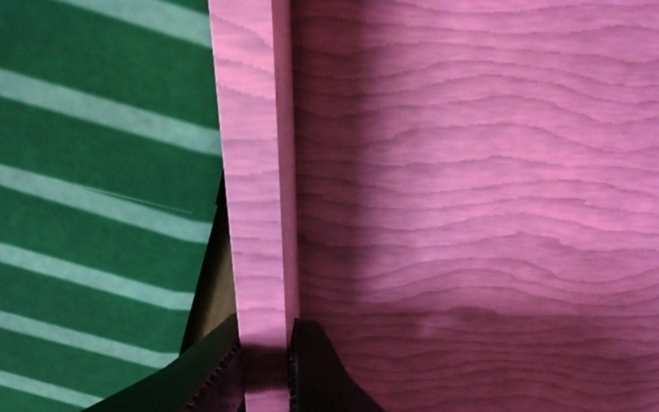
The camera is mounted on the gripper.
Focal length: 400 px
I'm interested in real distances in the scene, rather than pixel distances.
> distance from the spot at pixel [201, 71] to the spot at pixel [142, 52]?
15 millimeters
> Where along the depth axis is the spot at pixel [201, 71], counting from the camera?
101 millimeters
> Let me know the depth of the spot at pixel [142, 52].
99 millimeters
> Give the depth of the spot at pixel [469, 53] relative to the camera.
87 millimeters
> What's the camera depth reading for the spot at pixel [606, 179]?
97 millimeters
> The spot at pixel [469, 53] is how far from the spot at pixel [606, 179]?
46 millimeters
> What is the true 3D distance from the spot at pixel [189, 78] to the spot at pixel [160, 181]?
30 millimeters
